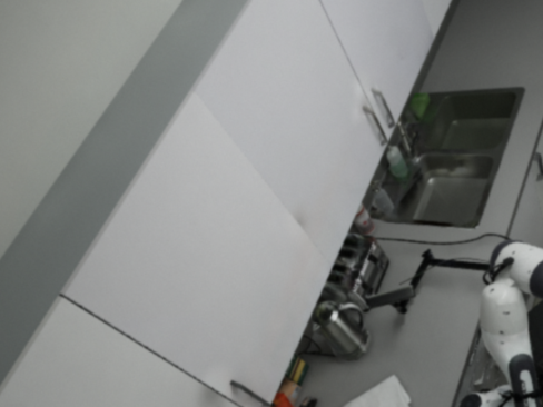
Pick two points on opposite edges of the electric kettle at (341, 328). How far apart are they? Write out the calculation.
Real span ≈ 18.0 cm
Edges: (327, 342), (362, 310)
Span in pixels = √((362 - 327)² + (342 - 310)²) = 47 px
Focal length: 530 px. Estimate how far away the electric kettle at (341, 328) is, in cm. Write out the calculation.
Distance = focal length · real span / span in pixels = 530 · 18.0 / 47 = 203.0 cm
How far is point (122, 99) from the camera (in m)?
1.365
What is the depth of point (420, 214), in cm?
254.3
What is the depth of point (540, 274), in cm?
119.8
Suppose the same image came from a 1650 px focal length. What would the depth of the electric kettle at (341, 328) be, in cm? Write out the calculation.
Distance = focal length · real span / span in pixels = 1650 · 18.0 / 47 = 631.9 cm
